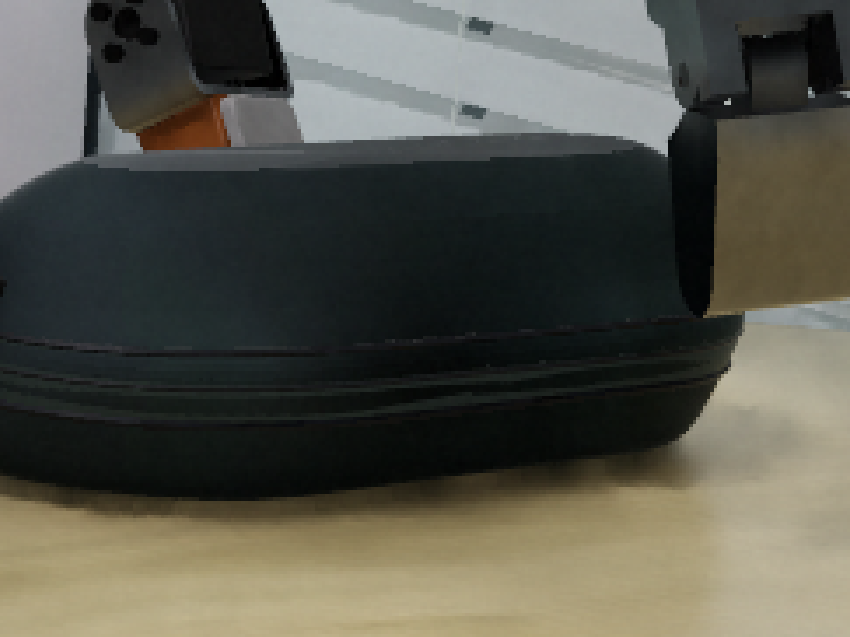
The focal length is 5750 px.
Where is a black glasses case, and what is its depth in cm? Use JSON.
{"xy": [452, 281], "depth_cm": 101.7}
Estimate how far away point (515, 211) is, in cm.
103.1
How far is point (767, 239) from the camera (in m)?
0.985
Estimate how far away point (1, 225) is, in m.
0.991
